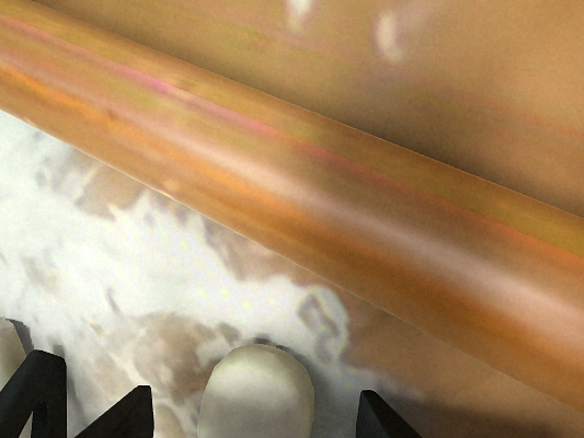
Could you estimate how far the wooden rolling pin located at (540,329) is from the camera? Its depth is about 2.3 inches.
Now find how far the surface at (222,426) is from the wooden rolling pin located at (540,329). Around 2.7 inches.
For this image, is the camera closer to the surface at (428,319) or not, when compared with the surface at (222,426)? yep
What's the z-distance of the surface at (571,174) from the camera? Approximately 2.9 inches.
Give me the depth of the surface at (373,129). Its depth is about 3.3 inches.
Calculate the distance from the surface at (18,285) to the surface at (394,134). Looks like 5.3 inches.
